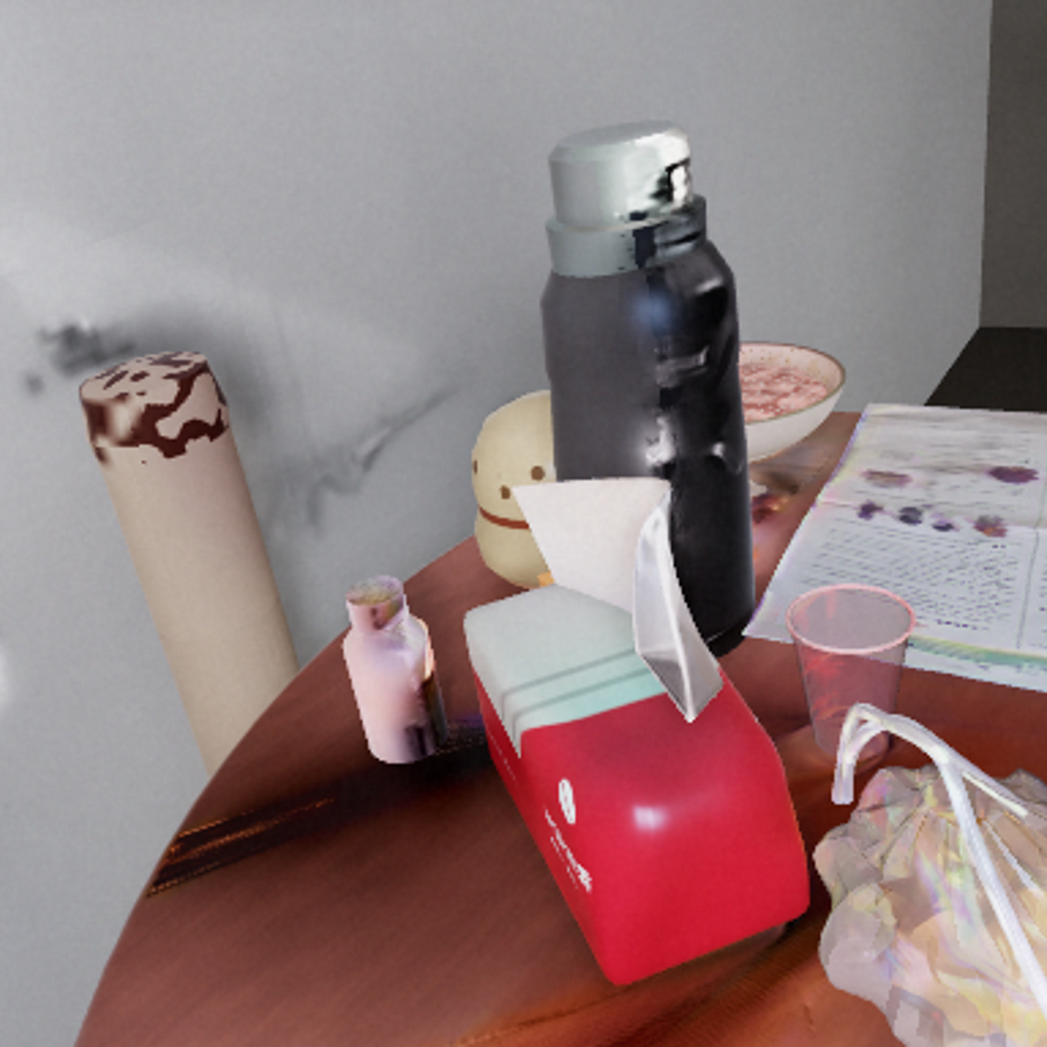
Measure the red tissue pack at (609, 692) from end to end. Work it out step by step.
Physical size ≈ 23.5 cm
Edge pixels: (526, 485), (713, 951)
Size in pixels = √((713 - 526)² + (951 - 485)²) = 502 px
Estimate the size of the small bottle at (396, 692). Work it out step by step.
Physical size ≈ 10.6 cm
Edge pixels: (371, 578), (412, 760)
Size in pixels = √((412 - 371)² + (760 - 578)²) = 187 px
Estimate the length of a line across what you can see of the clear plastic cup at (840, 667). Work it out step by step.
Physical size ≈ 5.1 cm
Edge pixels: (801, 677), (904, 651)
Size in pixels = √((904 - 801)² + (677 - 651)²) = 106 px
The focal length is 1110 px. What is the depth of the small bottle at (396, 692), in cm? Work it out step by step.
Distance from the camera = focal length × physical size / size in pixels = 1110 × 10.6 / 187 = 62.9 cm
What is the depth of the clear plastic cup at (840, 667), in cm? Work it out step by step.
Distance from the camera = focal length × physical size / size in pixels = 1110 × 5.1 / 106 = 53.4 cm
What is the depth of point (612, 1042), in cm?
44.7
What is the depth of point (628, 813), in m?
0.441
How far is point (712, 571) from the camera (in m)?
0.631
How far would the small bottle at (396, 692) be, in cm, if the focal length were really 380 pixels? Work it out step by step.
Distance from the camera = focal length × physical size / size in pixels = 380 × 10.6 / 187 = 21.5 cm
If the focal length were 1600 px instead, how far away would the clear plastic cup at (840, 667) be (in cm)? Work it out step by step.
Distance from the camera = focal length × physical size / size in pixels = 1600 × 5.1 / 106 = 77.0 cm
